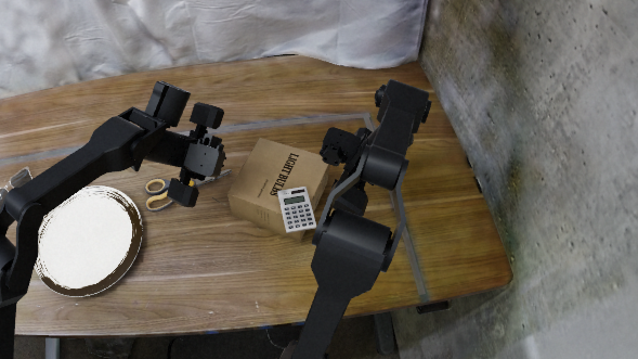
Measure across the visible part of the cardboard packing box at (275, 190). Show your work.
True size ≈ 16.9 cm
Endpoints: (262, 226), (293, 147)
Size in the image = √((293 - 262)² + (226 - 147)²) = 85 px
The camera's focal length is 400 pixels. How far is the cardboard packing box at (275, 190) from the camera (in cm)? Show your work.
Distance from the camera = focal length · true size / size in the image = 400 · 16.9 / 85 = 79.5 cm
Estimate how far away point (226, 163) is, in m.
0.898
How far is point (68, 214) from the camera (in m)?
0.825
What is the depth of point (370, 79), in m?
1.049
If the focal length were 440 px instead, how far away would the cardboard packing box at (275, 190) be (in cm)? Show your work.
Distance from the camera = focal length · true size / size in the image = 440 · 16.9 / 85 = 87.5 cm
